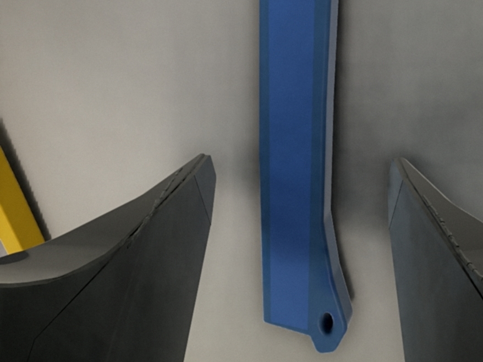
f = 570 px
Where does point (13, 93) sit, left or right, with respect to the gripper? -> Left.
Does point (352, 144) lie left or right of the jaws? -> Right!
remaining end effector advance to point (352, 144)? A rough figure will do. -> Approx. 1 cm.
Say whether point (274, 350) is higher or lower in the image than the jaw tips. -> Point (274, 350) is lower in the image.
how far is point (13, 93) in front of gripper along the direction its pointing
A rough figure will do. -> 4 cm more.
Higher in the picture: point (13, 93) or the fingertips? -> In the picture, point (13, 93) appears higher than the fingertips.
